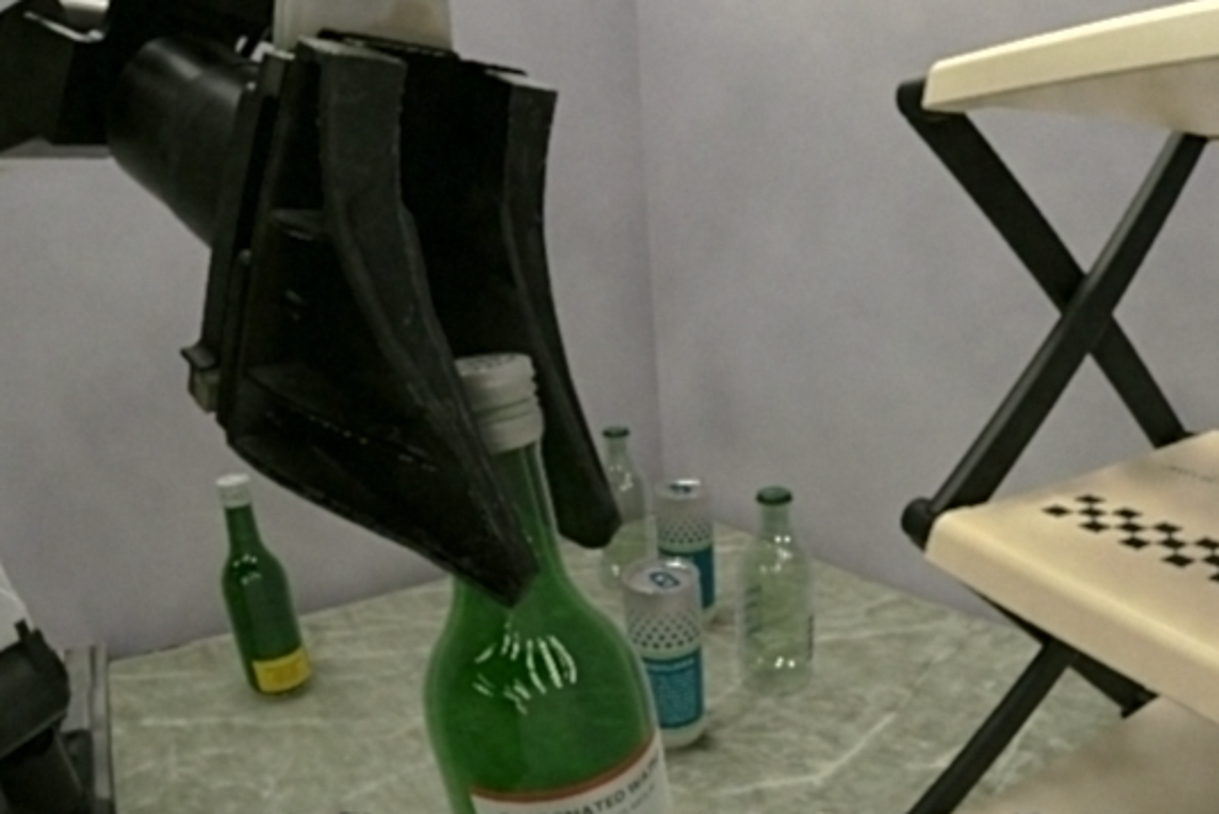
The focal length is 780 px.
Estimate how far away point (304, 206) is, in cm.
15.5
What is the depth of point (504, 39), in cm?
83.3
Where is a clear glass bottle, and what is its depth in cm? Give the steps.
Position in the image: (787, 623)
Edge pixels: (736, 613), (815, 613)
Size in pixels = 815 − 736 = 79 px
Physical size ≈ 6.0 cm
Distance from the camera = focal length × physical size / size in pixels = 780 × 6.0 / 79 = 59.2 cm
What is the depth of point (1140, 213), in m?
0.39
